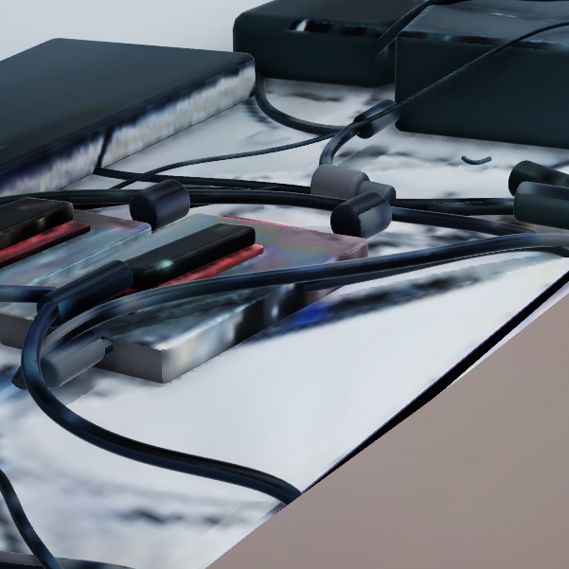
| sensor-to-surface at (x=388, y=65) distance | 0.664 m. |
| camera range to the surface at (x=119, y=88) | 0.615 m. |
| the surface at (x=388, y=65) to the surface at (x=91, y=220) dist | 0.207 m. |
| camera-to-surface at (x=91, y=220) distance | 0.510 m. |
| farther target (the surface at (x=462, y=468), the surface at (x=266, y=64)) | The surface at (x=266, y=64). |
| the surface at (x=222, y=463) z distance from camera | 0.372 m. |
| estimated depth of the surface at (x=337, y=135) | 0.571 m. |
